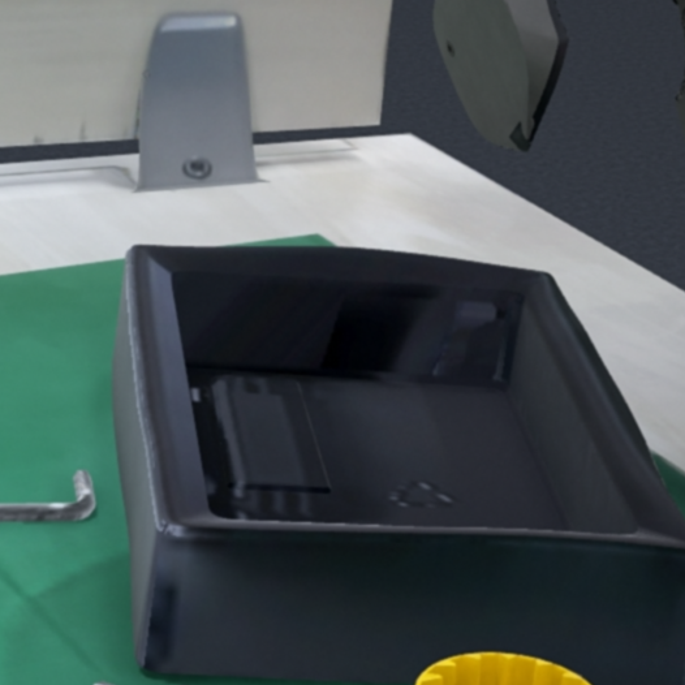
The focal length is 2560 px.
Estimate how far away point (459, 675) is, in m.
0.435
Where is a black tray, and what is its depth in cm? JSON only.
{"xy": [431, 530], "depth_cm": 53.5}
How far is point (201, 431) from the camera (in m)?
0.653
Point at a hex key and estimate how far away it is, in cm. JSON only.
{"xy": [34, 515], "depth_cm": 60.7}
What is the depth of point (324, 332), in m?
0.695
